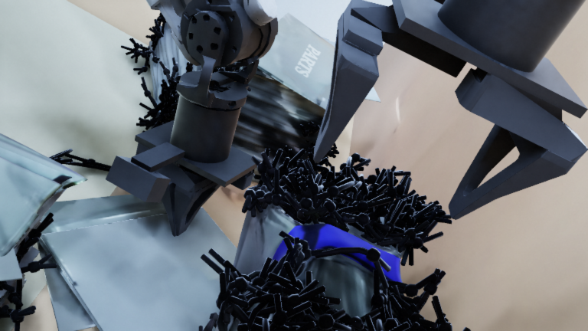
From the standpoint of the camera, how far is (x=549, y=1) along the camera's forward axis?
278mm

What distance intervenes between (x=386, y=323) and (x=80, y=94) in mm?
529

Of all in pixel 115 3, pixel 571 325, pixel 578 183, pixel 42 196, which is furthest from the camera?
pixel 115 3

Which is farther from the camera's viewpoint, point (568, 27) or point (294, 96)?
point (294, 96)

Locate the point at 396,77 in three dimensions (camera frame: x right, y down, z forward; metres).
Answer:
(0.164, -0.142, 0.990)

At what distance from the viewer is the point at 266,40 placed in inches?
21.37

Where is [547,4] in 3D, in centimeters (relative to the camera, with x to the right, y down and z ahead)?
(11.5, -7.3, 27.9)

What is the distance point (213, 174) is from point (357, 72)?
283 mm

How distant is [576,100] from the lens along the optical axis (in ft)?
0.995

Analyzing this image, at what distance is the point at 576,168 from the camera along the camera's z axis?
0.450m

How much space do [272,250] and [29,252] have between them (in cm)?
19.5

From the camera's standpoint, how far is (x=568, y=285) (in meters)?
0.388

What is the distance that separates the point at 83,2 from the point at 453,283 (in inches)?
28.13

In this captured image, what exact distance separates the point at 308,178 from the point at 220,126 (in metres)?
0.154

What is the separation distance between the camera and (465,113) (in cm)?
66.0

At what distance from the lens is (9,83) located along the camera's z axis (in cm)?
70.2

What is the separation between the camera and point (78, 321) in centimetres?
50.9

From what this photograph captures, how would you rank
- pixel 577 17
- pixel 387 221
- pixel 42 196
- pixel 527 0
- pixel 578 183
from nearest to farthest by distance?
pixel 527 0, pixel 42 196, pixel 578 183, pixel 387 221, pixel 577 17

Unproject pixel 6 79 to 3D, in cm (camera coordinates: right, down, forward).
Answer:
(-32.8, -9.8, 70.4)

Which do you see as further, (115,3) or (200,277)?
(115,3)

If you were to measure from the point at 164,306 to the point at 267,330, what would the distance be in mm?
253

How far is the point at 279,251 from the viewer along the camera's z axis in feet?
1.399
